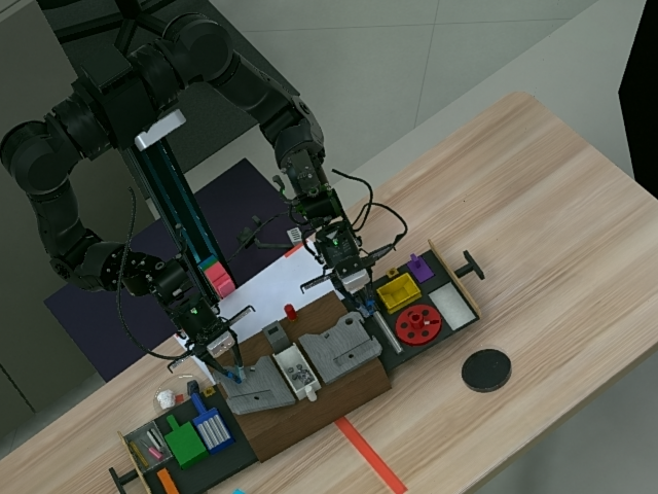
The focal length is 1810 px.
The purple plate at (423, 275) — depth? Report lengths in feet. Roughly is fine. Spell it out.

Ten feet

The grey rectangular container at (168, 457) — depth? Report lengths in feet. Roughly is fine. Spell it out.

Ten feet

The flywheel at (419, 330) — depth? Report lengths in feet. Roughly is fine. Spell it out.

Ten feet

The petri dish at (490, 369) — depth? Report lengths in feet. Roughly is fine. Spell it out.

Ten feet

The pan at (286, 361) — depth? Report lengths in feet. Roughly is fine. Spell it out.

Ten feet

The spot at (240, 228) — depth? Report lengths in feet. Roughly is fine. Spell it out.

Twelve feet

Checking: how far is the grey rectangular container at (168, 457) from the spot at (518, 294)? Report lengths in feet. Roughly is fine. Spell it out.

Two feet

